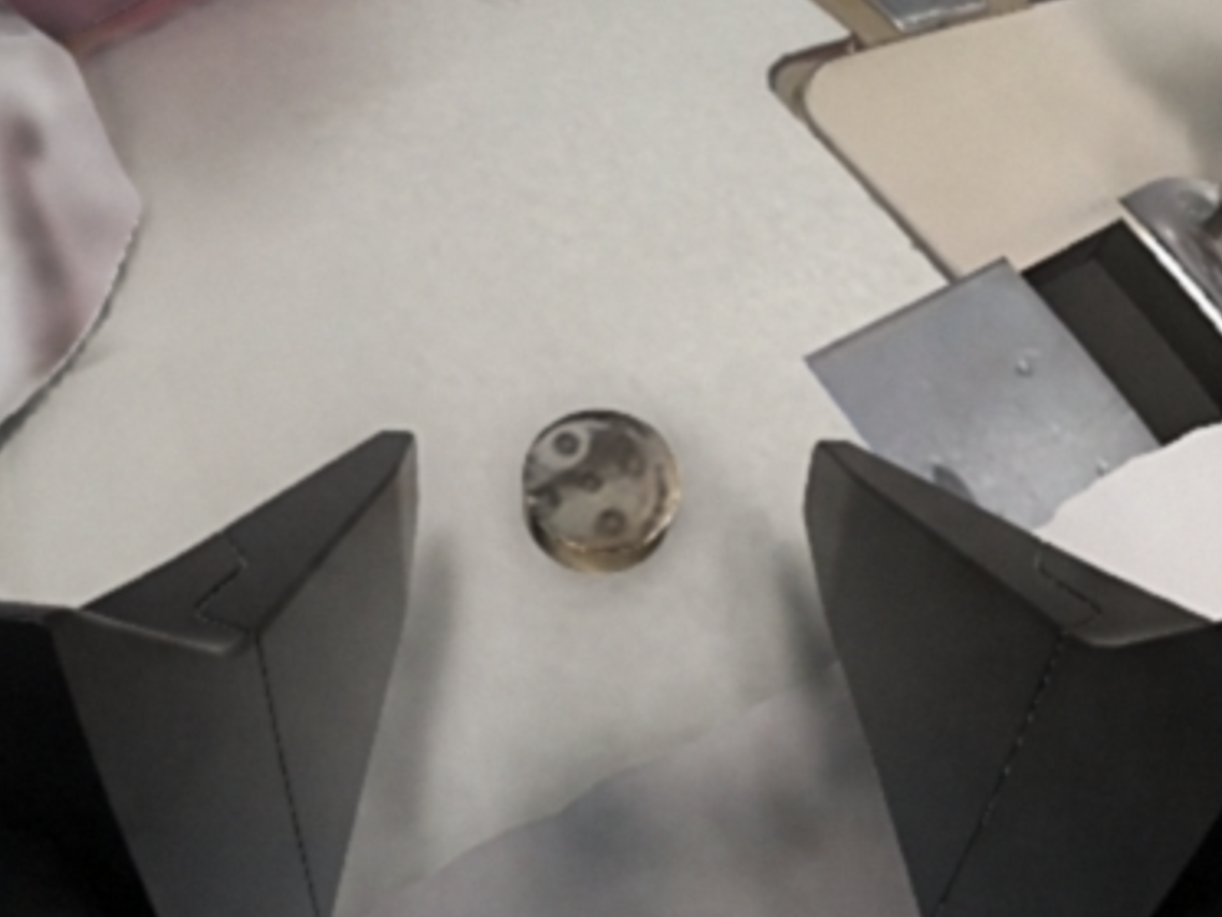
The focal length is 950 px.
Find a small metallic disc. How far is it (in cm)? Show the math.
Location: (599, 461)
Endpoints: (601, 410), (601, 574)
Span in pixels = 574 − 410 = 164 px
Real span ≈ 2.3 cm
Distance = focal length × real span ÷ span in pixels = 950 × 2.3 ÷ 164 = 13.3 cm
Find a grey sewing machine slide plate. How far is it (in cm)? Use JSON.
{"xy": [954, 389], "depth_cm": 14.8}
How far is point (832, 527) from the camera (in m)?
0.101
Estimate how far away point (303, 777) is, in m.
0.070
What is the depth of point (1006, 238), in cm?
16.6
